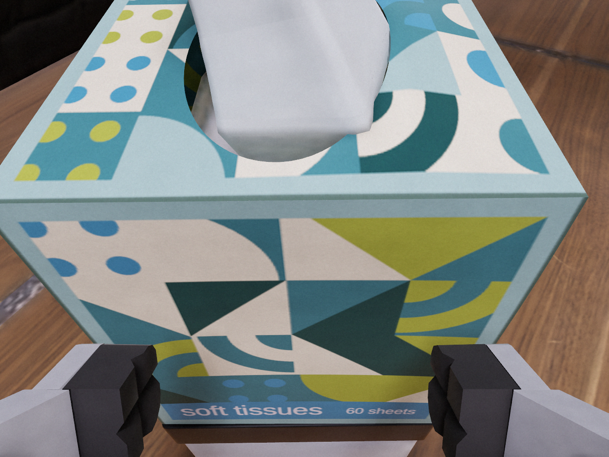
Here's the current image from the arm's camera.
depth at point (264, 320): 11.3 cm.
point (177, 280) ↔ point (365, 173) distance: 4.9 cm.
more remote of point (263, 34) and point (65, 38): Point (65, 38).
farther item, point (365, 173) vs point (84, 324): Point (84, 324).
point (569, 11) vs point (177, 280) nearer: Point (177, 280).
